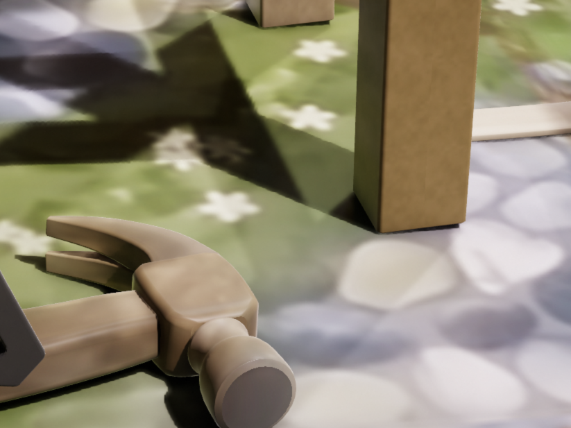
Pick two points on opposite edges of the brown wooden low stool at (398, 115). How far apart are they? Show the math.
Physical size: about 4.8 cm
Edge pixels: (355, 114), (473, 117)
Size in the image = sqrt((473 - 355)^2 + (117 - 114)^2) = 118 px
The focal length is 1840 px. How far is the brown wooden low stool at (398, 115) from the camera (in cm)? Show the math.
Distance from the camera = focal length * physical size / size in the image = 1840 * 4.8 / 118 = 74.8 cm
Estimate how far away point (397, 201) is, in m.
0.704
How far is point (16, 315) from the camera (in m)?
0.545
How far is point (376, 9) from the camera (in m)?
0.673
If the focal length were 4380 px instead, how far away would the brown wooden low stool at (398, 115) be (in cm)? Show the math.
Distance from the camera = focal length * physical size / size in the image = 4380 * 4.8 / 118 = 178.2 cm
